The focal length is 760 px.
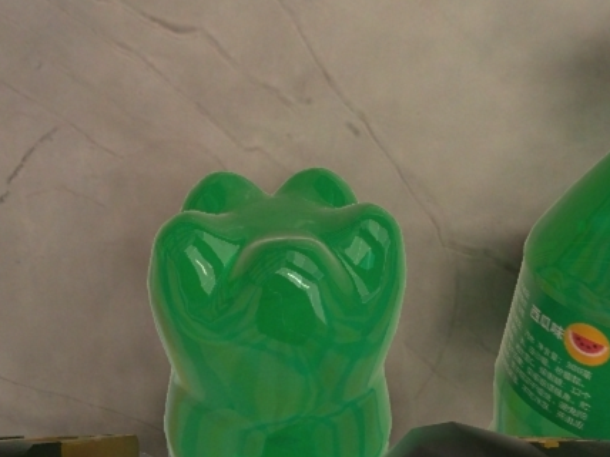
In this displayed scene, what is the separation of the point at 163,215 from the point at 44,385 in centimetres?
7.4

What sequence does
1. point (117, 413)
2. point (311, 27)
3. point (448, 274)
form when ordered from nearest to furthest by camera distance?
point (311, 27), point (448, 274), point (117, 413)

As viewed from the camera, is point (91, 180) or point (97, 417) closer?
point (91, 180)

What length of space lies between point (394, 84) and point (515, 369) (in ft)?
0.264

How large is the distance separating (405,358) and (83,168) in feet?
0.369

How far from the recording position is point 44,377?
243mm

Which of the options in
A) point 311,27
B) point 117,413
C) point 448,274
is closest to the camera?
point 311,27

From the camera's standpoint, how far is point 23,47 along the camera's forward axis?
0.198 meters

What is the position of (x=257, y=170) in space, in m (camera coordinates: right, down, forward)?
(-0.013, -0.016, 0.212)

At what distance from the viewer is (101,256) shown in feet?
0.735

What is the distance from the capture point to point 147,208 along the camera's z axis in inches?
8.55

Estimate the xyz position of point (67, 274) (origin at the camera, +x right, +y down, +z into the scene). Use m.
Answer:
(-0.071, 0.014, 0.227)

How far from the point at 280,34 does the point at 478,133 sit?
59mm

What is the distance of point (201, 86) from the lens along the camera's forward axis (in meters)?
0.202

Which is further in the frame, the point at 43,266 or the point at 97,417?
the point at 97,417

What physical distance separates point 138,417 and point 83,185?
8.3cm

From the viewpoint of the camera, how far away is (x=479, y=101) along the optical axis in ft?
0.665

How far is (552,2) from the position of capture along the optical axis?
19.2 cm

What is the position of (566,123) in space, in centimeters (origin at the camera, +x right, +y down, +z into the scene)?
(7.1, -2.8, 20.5)

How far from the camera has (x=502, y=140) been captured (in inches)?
8.15

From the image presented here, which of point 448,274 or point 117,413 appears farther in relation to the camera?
point 117,413

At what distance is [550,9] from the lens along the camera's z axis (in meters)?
0.192

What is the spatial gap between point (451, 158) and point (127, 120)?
89mm
